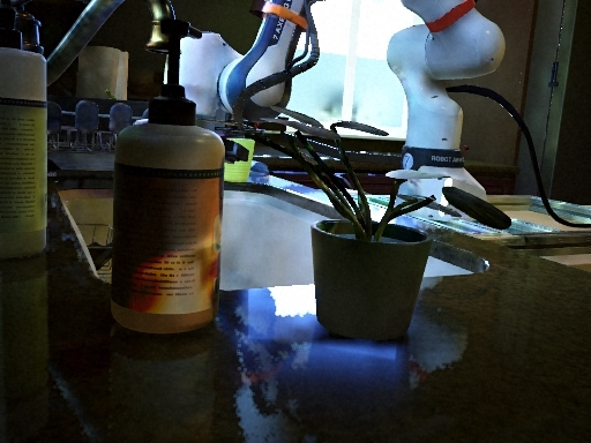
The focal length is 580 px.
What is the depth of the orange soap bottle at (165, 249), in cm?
34.7
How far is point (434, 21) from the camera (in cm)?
107.6
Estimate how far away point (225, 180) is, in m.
1.194
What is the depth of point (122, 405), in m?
0.268
